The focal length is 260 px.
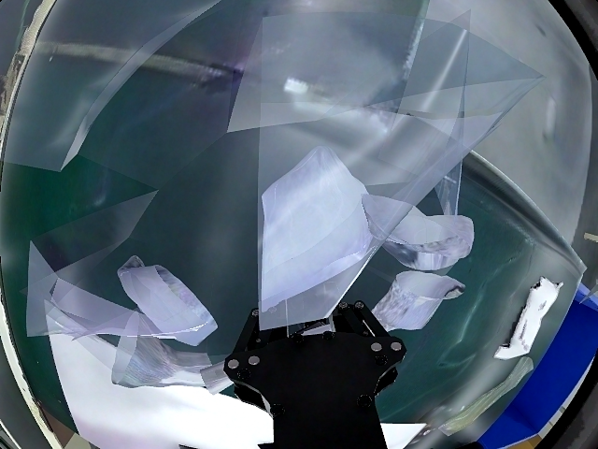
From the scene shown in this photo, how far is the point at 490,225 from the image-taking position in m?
0.188

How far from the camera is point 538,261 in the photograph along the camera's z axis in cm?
20.0

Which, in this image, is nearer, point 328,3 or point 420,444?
point 328,3

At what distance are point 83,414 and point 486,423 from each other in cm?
65.2

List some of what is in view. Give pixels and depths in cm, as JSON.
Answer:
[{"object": "crumpled white tissue", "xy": [519, 340], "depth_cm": 19.8}, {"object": "yellowish plastic pouch", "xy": [464, 417], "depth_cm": 22.4}]

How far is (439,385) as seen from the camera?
0.723ft

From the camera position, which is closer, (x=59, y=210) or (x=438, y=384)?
(x=59, y=210)

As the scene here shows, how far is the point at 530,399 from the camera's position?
57.1 cm

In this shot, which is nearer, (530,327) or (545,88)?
(530,327)

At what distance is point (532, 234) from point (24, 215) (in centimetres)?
54.7

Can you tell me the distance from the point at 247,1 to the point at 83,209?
0.726 ft

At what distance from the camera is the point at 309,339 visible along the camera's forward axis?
123mm

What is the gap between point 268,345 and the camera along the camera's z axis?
0.120 m

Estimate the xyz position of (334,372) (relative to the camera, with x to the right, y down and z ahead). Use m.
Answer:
(0.016, 0.067, 0.103)

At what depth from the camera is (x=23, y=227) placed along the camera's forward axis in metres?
0.167

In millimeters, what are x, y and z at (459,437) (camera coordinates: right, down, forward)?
(258, 343, 254)

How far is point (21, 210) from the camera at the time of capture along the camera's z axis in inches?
6.44

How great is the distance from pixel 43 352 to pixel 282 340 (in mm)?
374
